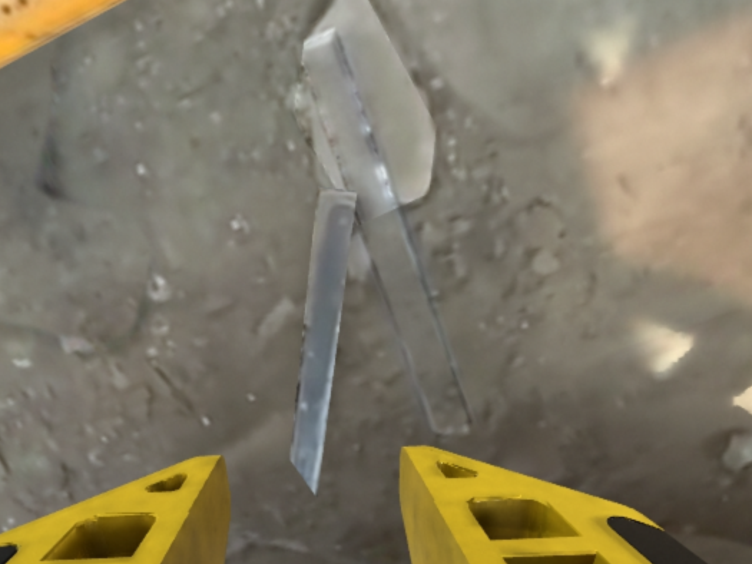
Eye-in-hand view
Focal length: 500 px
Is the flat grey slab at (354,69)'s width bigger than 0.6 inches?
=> yes
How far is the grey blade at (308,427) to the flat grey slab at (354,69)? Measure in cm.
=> 11.5 centimeters
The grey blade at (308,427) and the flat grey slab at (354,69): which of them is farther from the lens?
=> the grey blade
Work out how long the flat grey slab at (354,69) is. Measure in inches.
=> 2.2 inches
